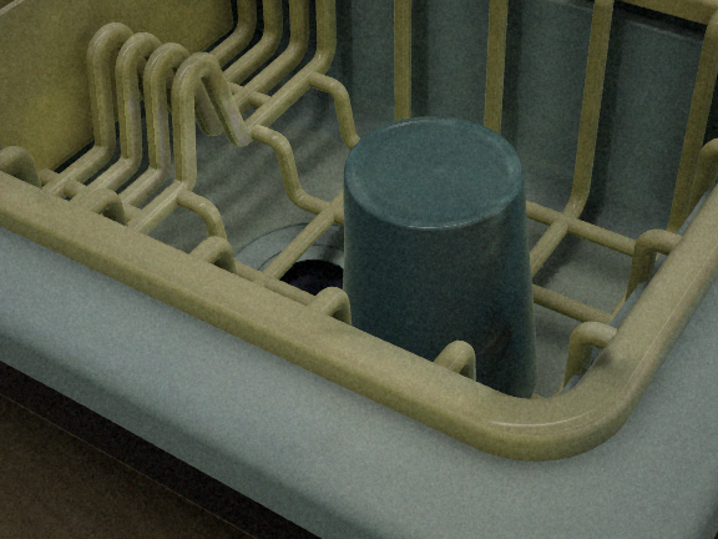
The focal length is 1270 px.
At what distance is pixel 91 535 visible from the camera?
29.0cm

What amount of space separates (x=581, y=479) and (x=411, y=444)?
2.6cm

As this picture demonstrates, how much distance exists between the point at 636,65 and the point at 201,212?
10.4 centimetres

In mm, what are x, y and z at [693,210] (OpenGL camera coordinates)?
(62, 11, -238)

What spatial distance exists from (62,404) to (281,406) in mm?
95

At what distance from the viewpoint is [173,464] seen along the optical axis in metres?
0.27

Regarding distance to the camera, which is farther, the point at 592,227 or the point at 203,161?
the point at 203,161

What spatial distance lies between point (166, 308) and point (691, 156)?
0.13 m

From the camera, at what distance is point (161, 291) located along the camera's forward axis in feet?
0.71

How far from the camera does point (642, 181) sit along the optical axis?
0.31 metres

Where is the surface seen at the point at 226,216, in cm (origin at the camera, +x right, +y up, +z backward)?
(-3.4, 1.4, -33.0)

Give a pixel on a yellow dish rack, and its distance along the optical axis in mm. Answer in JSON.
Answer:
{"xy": [3, 119], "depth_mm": 287}

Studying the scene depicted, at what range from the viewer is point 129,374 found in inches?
8.18

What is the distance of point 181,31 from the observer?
32.8cm

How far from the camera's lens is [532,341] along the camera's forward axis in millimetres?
258

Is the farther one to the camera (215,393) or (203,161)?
(203,161)

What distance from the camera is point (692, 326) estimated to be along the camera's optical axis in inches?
8.25
